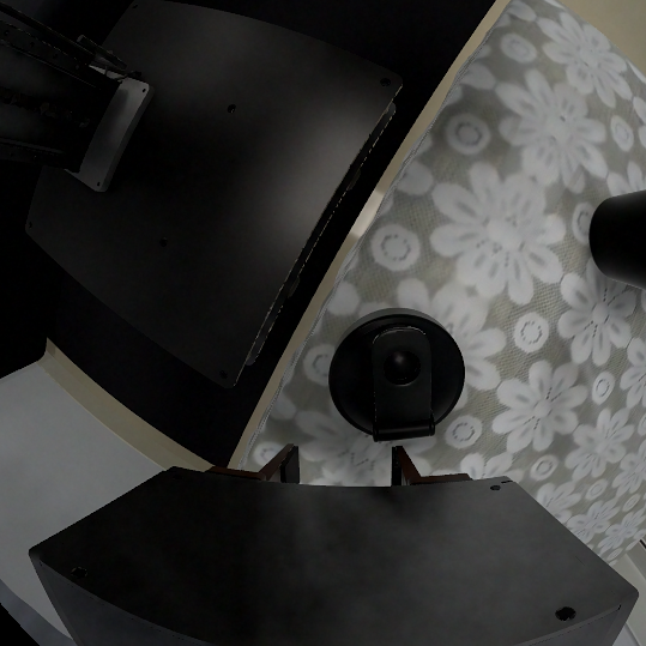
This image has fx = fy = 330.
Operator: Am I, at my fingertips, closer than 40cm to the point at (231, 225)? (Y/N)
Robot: Y.
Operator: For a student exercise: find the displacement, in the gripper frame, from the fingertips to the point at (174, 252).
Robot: Left 23.7cm, up 18.6cm and forward 17.1cm.
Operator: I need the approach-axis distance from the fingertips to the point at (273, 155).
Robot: 13.9cm.
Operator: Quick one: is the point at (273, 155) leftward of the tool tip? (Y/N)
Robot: Y.
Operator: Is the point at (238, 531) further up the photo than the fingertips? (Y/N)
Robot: N.
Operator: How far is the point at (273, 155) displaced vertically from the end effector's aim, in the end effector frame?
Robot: Up 29.4cm.
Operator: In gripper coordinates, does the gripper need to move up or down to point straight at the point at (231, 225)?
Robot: Up.
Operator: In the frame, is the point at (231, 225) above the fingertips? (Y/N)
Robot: Y.
